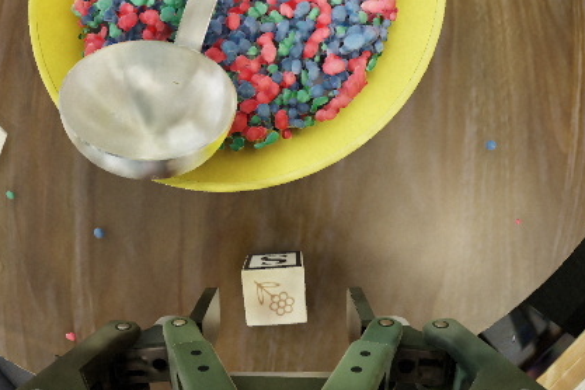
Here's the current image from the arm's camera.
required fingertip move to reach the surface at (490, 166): 12 cm to the right / 6 cm up / 4 cm forward.
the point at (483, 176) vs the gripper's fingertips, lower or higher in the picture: Higher.
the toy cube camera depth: 19 cm.
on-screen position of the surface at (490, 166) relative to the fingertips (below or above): Above.
